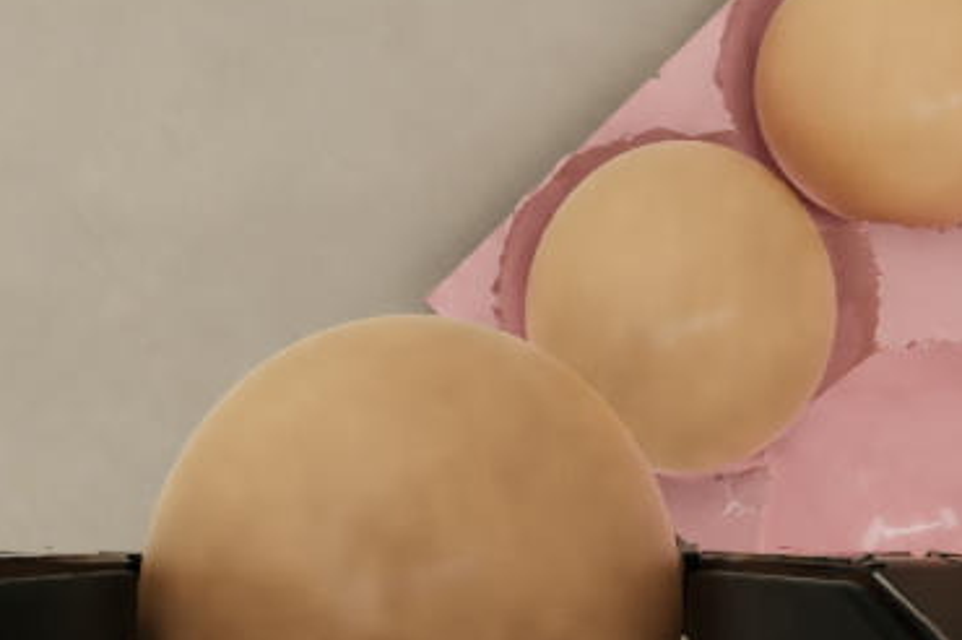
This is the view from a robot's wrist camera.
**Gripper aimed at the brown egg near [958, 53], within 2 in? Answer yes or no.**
No.

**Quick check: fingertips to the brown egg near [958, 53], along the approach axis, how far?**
6.7 cm.

